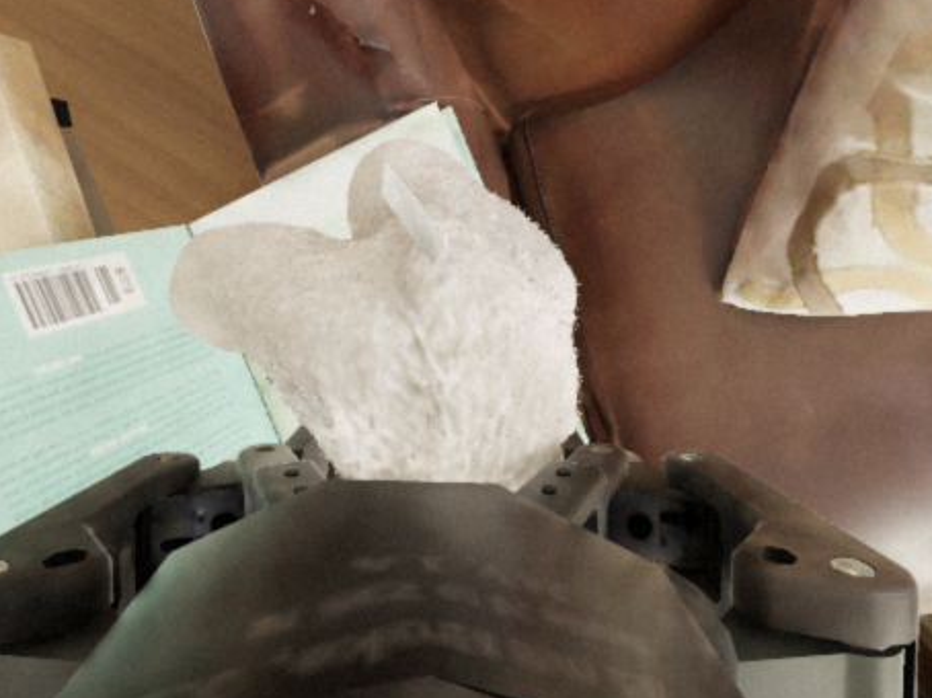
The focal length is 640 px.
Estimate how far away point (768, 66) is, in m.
0.46
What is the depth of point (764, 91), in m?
0.47
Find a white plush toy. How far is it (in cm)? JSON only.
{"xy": [378, 333], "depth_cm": 14.4}
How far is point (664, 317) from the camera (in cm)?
51.0
